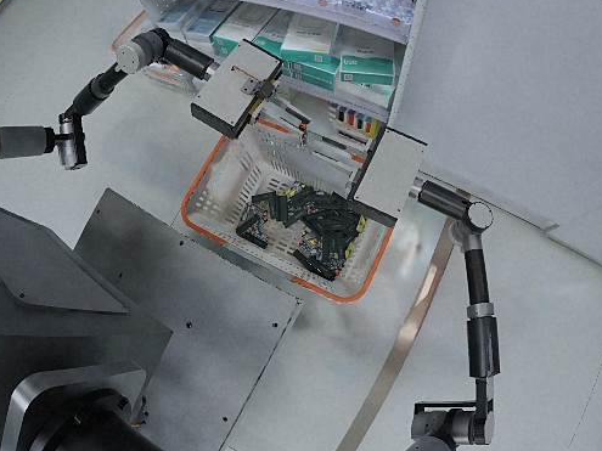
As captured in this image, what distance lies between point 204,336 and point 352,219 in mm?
544

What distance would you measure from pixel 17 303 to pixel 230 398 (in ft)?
1.440

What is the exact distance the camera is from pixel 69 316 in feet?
0.788

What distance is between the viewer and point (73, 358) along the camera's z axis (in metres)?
0.221

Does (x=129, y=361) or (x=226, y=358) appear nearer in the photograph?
(x=129, y=361)

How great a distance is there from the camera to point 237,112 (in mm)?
477

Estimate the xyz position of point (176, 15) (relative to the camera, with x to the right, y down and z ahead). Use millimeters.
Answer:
(-302, -490, 635)

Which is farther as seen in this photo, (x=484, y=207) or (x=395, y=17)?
(x=484, y=207)

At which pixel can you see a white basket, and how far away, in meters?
(248, 136), 0.908 meters

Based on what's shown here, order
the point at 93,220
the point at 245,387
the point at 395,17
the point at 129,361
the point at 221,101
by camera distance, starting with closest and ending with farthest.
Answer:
the point at 129,361 → the point at 395,17 → the point at 221,101 → the point at 245,387 → the point at 93,220

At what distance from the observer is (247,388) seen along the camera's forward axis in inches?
21.34

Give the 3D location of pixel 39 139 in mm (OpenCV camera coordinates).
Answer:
(-554, -168, 530)

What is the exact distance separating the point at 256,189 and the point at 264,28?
20.28 inches

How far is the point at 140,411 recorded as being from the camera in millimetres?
534

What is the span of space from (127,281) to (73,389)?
0.480m

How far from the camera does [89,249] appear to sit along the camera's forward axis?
0.638 meters

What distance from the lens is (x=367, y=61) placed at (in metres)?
0.542

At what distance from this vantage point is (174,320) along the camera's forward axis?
585 mm
